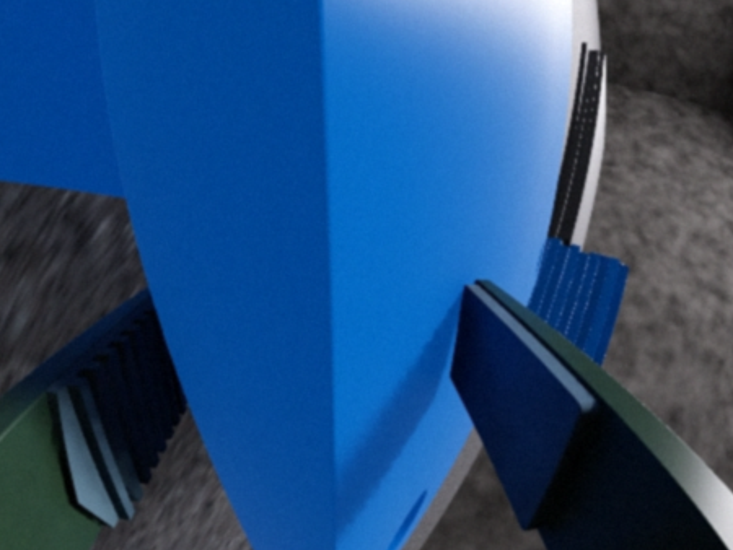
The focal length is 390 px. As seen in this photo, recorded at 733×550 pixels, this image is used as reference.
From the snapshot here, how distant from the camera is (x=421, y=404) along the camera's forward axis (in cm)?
8.0

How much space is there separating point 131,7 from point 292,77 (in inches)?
1.01

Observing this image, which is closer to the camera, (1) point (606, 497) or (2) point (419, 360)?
(1) point (606, 497)

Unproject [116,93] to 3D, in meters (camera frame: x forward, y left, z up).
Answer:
(0.039, 0.030, 0.024)

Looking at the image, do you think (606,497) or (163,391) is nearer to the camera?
(606,497)

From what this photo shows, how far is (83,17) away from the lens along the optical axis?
0.198 ft

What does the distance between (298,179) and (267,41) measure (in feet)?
0.04

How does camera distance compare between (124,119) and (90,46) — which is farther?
(90,46)

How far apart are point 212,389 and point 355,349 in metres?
0.03

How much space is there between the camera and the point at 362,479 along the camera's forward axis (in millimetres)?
61

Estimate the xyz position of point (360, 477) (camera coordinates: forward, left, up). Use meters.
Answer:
(0.060, 0.000, -0.034)

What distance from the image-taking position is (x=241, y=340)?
4.5cm

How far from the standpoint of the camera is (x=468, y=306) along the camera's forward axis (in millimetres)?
78

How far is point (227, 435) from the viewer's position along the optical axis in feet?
0.21

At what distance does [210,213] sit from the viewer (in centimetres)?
3.8

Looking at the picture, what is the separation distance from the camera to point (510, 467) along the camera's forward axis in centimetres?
5.3

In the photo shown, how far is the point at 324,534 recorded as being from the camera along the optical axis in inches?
2.42

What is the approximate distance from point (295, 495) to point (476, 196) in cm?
6.3

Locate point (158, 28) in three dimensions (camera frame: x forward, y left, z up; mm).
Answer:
(30, 20, 26)

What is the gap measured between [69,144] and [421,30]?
0.266 ft

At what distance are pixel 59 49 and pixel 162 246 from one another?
0.07m
